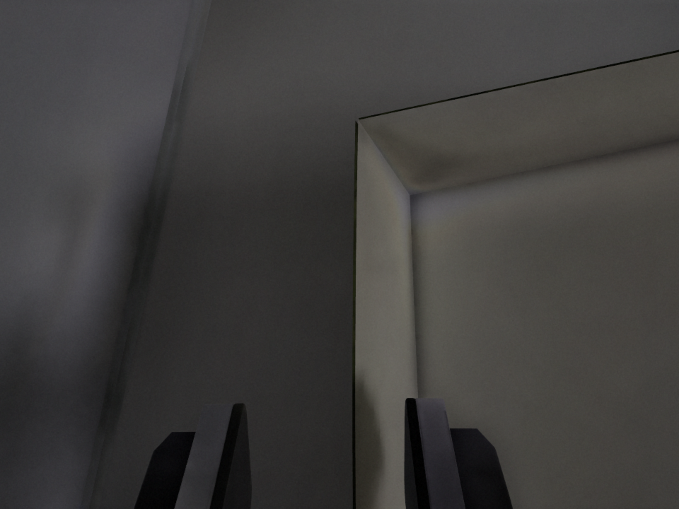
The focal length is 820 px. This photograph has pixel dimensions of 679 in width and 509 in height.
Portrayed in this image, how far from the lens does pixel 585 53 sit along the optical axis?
27.6 cm

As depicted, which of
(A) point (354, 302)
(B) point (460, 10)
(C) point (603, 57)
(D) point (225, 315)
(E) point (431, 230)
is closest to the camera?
(A) point (354, 302)

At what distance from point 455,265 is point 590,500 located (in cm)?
5.6

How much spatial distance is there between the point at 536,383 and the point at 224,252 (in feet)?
0.637

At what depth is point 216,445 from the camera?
0.122 metres

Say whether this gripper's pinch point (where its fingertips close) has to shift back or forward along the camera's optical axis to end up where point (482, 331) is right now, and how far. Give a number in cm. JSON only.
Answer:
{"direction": "forward", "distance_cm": 3.7}

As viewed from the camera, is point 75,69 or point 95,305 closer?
point 75,69

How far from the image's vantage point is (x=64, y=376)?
33.2 centimetres

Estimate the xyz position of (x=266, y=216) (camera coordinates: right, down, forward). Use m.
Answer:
(-0.029, -0.015, 0.330)

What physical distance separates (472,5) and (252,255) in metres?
0.129

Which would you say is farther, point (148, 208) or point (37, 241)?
point (148, 208)

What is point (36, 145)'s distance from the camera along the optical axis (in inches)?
11.63

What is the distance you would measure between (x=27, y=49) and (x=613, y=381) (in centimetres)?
22.4

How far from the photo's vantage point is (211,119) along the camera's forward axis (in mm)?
346

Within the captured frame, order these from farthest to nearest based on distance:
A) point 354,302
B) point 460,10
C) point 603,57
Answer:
1. point 460,10
2. point 603,57
3. point 354,302

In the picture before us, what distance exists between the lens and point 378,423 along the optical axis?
161mm

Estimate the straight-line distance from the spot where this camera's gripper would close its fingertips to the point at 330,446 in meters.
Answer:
0.176

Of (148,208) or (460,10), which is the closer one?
(460,10)

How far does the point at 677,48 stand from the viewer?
0.863 feet

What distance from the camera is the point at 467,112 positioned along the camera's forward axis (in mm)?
154

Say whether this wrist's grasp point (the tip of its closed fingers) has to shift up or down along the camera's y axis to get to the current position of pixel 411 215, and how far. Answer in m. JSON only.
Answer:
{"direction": "up", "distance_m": 0.041}

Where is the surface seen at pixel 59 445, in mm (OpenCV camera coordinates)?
(-114, 78, 337)

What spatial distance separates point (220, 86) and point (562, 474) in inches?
9.28

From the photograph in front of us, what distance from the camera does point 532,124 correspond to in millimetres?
156

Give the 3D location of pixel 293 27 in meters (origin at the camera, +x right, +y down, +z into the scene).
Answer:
(-0.019, -0.092, 0.331)

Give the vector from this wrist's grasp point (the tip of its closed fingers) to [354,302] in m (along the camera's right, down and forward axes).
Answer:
(0.004, -0.023, 0.018)

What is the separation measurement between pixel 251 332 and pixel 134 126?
0.096 meters
